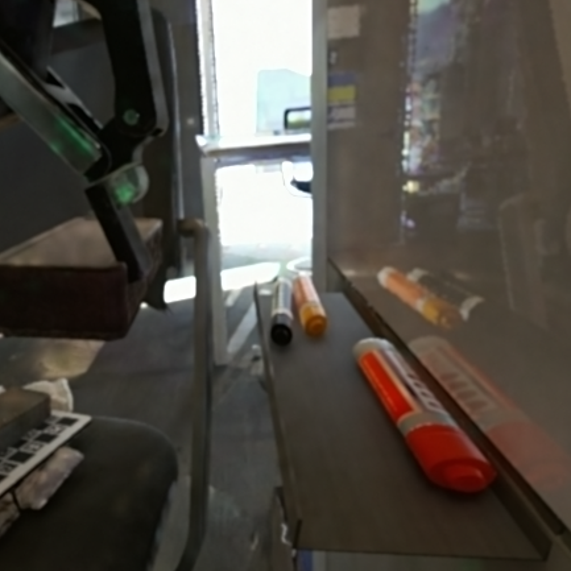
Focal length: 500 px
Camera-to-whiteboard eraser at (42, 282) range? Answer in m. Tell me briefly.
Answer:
The depth is 0.158 meters.
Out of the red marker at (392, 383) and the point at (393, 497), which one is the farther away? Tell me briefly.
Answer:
My answer is the red marker at (392, 383).
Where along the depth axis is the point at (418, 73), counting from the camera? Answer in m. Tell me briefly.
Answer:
Roughly 0.275 meters.
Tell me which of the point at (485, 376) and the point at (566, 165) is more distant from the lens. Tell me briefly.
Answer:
The point at (485, 376) is the more distant one.
